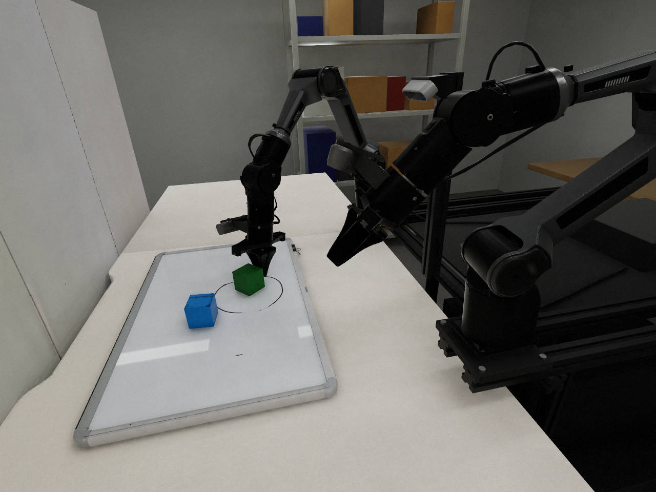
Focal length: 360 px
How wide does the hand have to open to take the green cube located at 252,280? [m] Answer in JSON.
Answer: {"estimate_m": 0.067}
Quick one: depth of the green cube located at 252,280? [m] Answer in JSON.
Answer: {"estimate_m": 0.774}
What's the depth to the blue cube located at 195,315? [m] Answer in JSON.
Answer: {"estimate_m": 0.671}
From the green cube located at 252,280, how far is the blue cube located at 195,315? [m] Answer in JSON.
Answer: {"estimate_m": 0.145}
